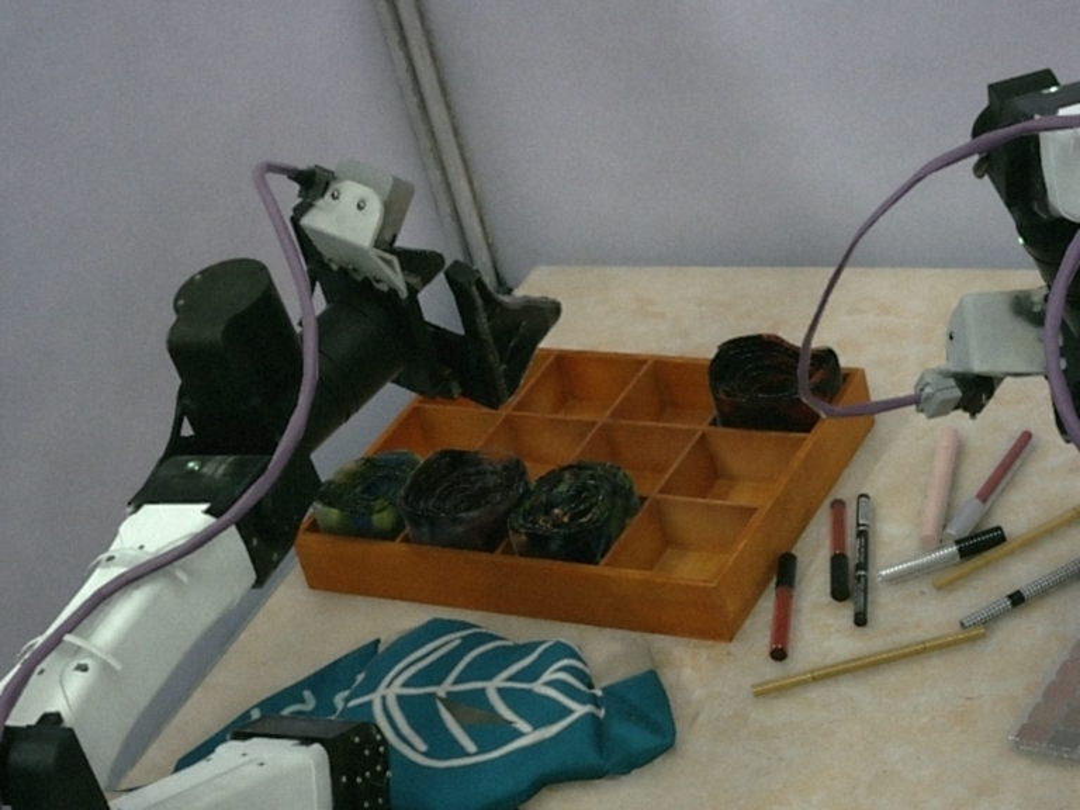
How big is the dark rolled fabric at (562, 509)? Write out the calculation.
Actual span ~ 8.6 cm
Edge pixels: (513, 504), (634, 517)
Span in the image = sqrt((634 - 513)**2 + (517 - 504)**2) = 122 px
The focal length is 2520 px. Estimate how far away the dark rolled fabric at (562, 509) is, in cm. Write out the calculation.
Distance = focal length * actual span / span in the image = 2520 * 8.6 / 122 = 177.6 cm
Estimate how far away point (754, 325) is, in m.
2.023
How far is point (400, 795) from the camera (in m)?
1.592
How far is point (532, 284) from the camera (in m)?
2.174
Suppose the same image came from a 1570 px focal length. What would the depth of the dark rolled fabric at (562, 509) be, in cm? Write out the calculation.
Distance = focal length * actual span / span in the image = 1570 * 8.6 / 122 = 110.7 cm
